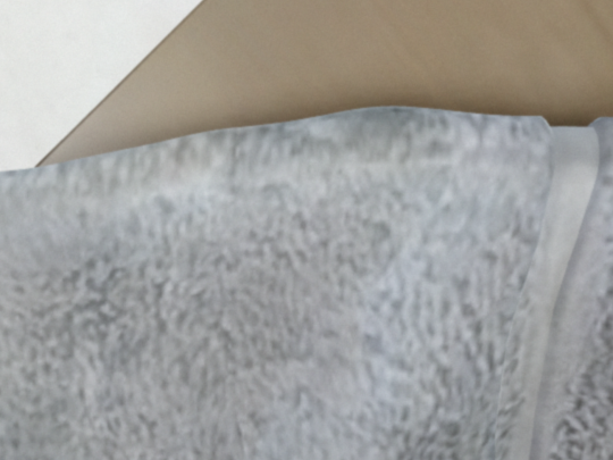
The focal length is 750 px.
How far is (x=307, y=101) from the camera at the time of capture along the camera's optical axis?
155 mm

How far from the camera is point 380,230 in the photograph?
137 millimetres

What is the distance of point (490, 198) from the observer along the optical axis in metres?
0.134

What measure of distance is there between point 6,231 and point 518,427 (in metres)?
0.106

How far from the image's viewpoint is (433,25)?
0.154m

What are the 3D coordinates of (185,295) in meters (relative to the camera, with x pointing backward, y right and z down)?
(-0.142, -0.023, 0.013)

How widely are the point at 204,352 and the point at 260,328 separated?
12 mm

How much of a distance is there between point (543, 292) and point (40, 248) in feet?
0.302

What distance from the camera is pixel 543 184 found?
0.438 feet

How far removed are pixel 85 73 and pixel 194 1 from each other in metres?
0.143

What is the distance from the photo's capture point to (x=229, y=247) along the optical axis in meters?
0.139

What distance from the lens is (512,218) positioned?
0.133 m

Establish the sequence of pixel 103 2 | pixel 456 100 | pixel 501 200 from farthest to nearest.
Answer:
pixel 103 2
pixel 456 100
pixel 501 200

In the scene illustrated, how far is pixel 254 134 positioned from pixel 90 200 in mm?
33

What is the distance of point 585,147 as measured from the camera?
0.138 m

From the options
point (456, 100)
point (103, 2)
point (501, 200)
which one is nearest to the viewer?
point (501, 200)

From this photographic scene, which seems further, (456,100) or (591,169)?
(456,100)

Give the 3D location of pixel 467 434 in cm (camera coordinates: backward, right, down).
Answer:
(-14.0, 3.0, 3.8)

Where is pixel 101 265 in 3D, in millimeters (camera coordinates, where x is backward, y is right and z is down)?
(-138, -38, 7)

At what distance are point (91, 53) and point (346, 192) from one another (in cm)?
75.9

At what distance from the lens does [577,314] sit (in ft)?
0.456
